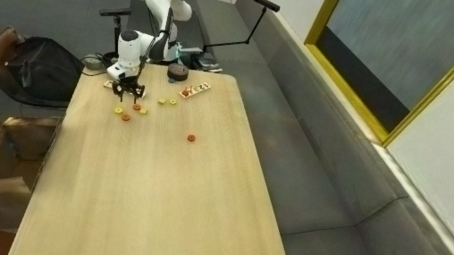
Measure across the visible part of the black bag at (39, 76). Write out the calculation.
True span ~ 38.1 cm
Opposite edges: (30, 96), (57, 42)
Span in the image = sqrt((57 - 30)**2 + (96 - 42)**2) = 60 px
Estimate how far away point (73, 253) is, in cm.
84.6
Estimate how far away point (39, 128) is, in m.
1.162
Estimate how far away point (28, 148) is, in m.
1.231
